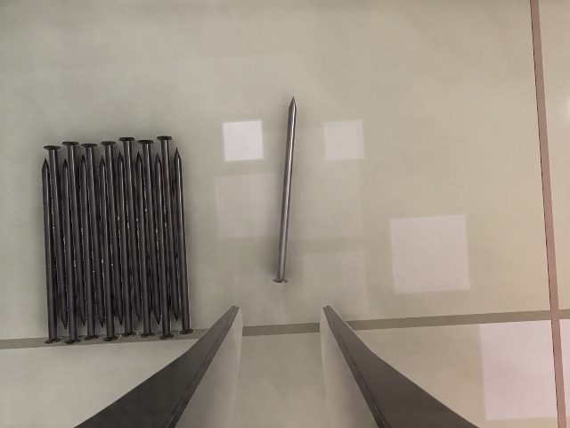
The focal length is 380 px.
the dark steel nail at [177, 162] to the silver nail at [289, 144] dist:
5 cm
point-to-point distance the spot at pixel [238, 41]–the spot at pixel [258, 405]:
15 cm
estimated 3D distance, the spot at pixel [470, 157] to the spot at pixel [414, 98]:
3 cm
